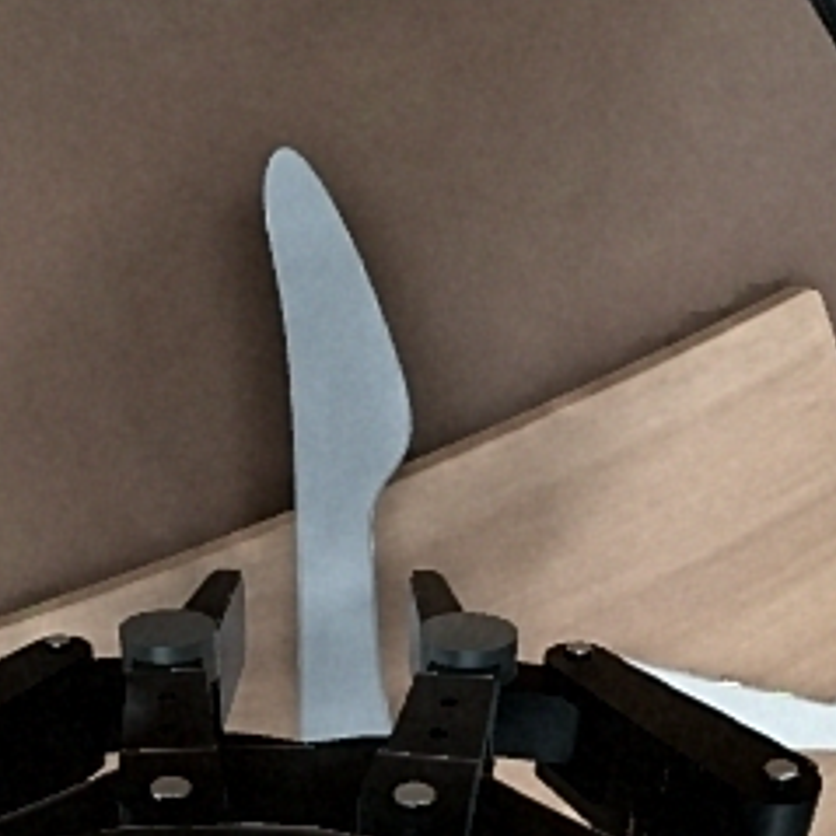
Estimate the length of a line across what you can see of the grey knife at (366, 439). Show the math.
Actual size ≈ 2.6 cm
Edges: (293, 444), (409, 437)
Size in pixels = sqrt((409 - 293)^2 + (444 - 437)^2) = 116 px
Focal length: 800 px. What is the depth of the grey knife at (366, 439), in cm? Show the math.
Distance from the camera = focal length * actual size / size in pixels = 800 * 2.6 / 116 = 17.9 cm
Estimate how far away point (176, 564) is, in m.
0.19
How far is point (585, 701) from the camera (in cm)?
11.1
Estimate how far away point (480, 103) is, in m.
0.20
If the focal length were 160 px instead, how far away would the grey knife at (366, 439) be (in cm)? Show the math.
Distance from the camera = focal length * actual size / size in pixels = 160 * 2.6 / 116 = 3.6 cm
